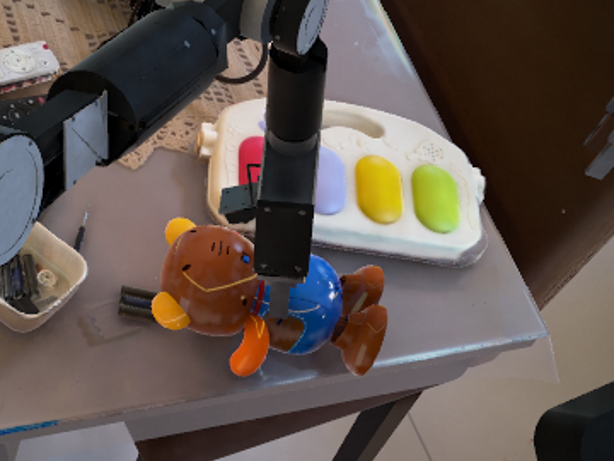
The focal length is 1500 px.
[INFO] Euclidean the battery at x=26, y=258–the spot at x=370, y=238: 33 cm.
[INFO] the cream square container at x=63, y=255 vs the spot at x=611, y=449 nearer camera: The spot at x=611, y=449.
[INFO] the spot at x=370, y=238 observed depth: 143 cm.
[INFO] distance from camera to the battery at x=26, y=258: 131 cm.
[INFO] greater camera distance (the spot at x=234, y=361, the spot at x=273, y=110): The spot at x=234, y=361.
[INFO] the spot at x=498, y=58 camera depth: 174 cm.
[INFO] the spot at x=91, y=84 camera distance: 88 cm.
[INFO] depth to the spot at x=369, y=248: 144 cm.
